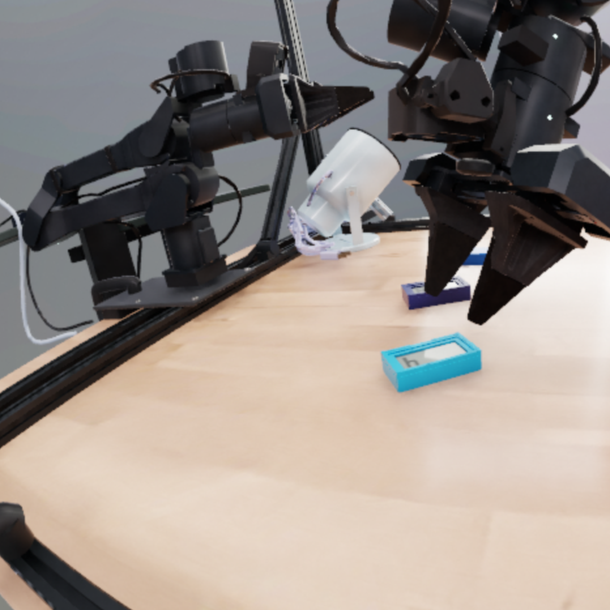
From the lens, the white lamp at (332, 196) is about 62.4cm away.
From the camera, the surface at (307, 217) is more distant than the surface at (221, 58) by 22.1cm.
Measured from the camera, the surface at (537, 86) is 20.2cm away.
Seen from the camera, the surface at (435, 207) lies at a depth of 27.7cm.
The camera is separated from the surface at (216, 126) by 43.7cm.
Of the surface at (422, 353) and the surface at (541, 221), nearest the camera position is the surface at (541, 221).
